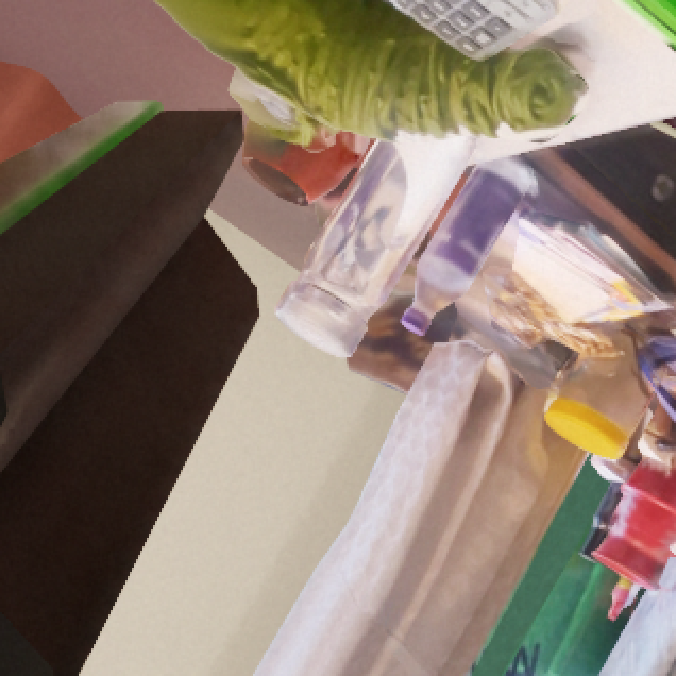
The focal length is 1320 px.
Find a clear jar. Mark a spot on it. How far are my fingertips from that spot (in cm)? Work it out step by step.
Where the fingertips would meet: pixel (484, 207), depth ≈ 12.8 cm
Clear jar: pixel (390, 215), depth ≈ 119.8 cm
Forward = object depth − fingertip depth = 119.8 − 12.8 = 107.0 cm
Right of the fingertips ≈ -7.0 cm
Down from the fingertips ≈ -19.7 cm
Total distance = √(forward² + right² + down²) = √(107.0² + (-7.0)² + (-19.7)²) = 109.0 cm
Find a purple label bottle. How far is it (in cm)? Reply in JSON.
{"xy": [464, 228], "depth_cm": 129.7}
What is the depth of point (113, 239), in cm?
8.1
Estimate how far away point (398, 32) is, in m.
1.057
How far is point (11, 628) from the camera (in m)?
0.068
